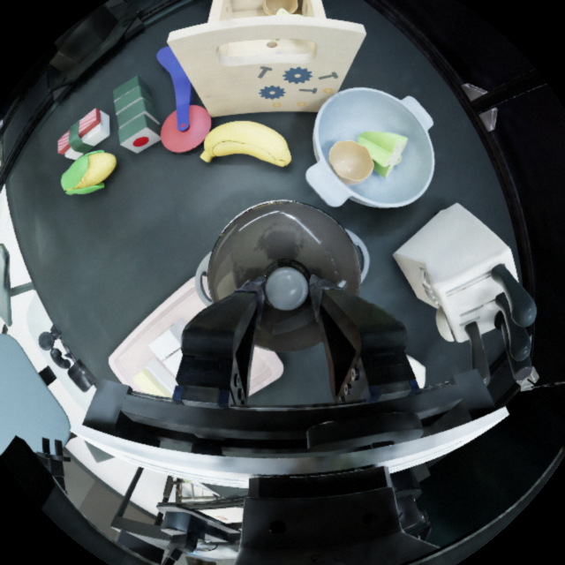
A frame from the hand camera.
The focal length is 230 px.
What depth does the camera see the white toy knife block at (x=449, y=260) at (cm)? 14.3 cm
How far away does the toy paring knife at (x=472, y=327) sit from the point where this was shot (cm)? 13.0 cm
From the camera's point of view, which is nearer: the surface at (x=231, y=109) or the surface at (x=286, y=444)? The surface at (x=286, y=444)
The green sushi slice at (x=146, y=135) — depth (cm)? 17.6 cm
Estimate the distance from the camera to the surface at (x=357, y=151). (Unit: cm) 19.0 cm
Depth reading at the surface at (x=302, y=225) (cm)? 14.8 cm
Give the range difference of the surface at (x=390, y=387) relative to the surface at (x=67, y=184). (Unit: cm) -10.2 cm
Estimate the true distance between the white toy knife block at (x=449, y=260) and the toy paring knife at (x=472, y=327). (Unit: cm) 5.5 cm
